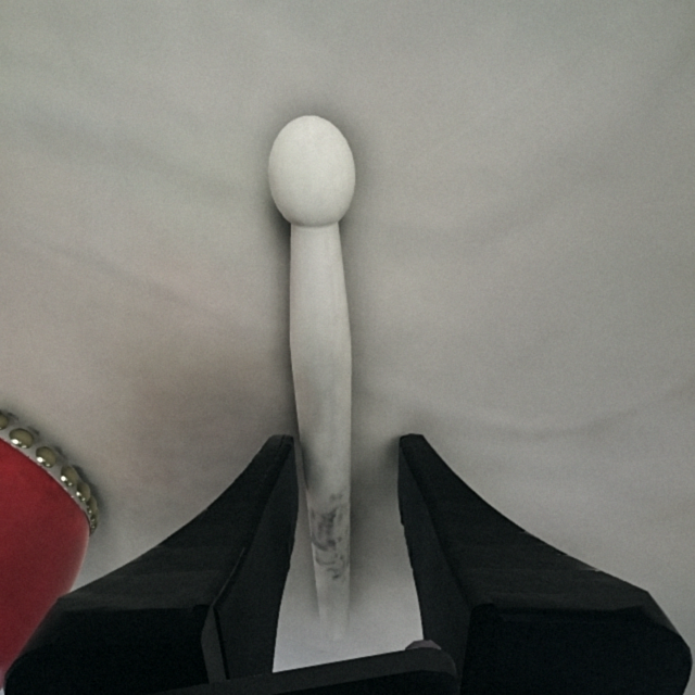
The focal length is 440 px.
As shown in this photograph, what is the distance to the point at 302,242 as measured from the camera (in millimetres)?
79

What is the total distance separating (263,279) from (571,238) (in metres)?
0.06

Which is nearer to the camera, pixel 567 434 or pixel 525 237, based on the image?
pixel 525 237

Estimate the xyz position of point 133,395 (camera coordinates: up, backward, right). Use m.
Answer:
(-0.016, -0.148, -0.072)

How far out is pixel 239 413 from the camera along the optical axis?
0.14 meters

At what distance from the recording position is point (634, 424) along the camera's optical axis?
10.0 centimetres

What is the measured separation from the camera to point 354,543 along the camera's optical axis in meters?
0.17

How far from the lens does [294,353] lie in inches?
3.76

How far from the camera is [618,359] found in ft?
0.30

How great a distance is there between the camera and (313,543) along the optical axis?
15.3cm

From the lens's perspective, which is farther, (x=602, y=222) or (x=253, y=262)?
(x=253, y=262)

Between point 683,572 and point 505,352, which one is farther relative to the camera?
point 683,572

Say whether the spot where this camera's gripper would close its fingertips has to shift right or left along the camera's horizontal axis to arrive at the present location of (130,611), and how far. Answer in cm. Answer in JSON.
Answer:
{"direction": "left", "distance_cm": 2.6}

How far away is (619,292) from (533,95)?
0.127ft

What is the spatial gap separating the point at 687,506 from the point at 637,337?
5.7 centimetres

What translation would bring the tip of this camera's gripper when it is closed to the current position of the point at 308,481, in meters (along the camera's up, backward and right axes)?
(-0.005, -0.002, -0.011)

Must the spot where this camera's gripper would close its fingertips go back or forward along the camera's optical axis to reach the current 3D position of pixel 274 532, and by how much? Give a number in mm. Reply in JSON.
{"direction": "back", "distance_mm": 28}

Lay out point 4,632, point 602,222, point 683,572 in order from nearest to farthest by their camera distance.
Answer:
1. point 602,222
2. point 683,572
3. point 4,632

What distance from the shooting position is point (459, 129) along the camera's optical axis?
0.07 metres

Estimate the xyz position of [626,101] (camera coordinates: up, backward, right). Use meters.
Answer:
(0.035, -0.064, 0.040)

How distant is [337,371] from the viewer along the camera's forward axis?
9.7 cm

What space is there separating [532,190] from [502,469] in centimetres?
7.7

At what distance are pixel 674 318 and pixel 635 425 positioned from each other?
2.9cm

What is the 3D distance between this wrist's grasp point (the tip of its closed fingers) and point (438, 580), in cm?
5.1

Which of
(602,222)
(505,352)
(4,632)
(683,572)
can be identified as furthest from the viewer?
(4,632)

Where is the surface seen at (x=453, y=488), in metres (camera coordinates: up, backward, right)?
(-0.030, -0.093, 0.022)
